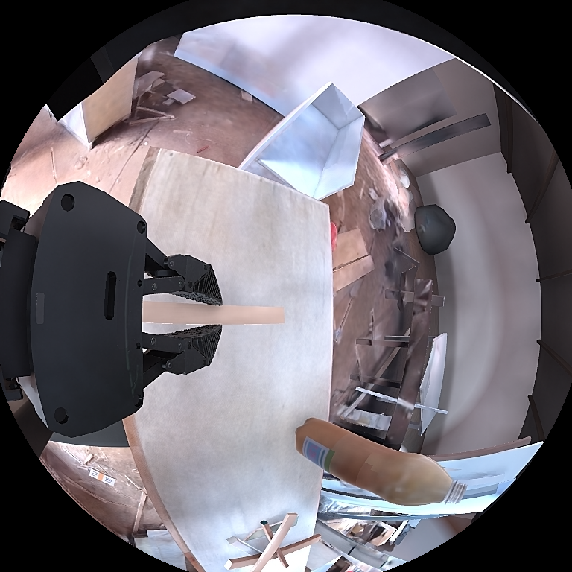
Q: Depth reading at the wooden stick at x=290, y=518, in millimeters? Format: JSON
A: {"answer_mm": 254}
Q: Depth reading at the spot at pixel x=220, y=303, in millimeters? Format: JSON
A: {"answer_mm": 186}
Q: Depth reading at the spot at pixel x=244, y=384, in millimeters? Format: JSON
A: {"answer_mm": 286}
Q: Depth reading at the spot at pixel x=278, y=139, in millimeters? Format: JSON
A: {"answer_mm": 893}
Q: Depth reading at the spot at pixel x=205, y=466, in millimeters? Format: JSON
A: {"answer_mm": 222}
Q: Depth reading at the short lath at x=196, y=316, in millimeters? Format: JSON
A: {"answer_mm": 180}
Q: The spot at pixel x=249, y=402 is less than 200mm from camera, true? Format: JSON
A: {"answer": false}
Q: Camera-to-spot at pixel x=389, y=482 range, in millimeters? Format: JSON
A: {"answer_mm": 150}
